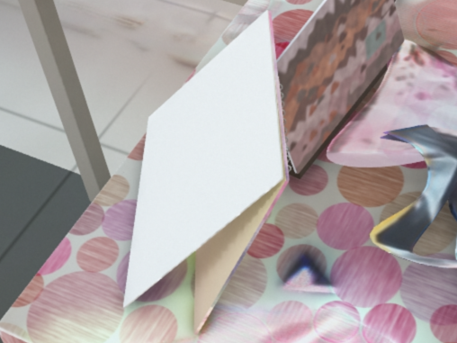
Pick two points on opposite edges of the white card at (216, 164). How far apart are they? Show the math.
True size: about 23.2 cm
Edges: (194, 333), (233, 40)
Size in pixels = sqrt((233 - 194)^2 + (333 - 40)^2) = 296 px
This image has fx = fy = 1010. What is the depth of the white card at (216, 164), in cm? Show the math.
Depth = focal length * true size / size in pixels = 1010 * 23.2 / 296 = 79.2 cm
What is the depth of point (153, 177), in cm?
83.9
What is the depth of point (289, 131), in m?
0.82
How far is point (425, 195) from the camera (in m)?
0.80
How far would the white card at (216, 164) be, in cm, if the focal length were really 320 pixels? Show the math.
Depth = focal length * true size / size in pixels = 320 * 23.2 / 296 = 25.1 cm
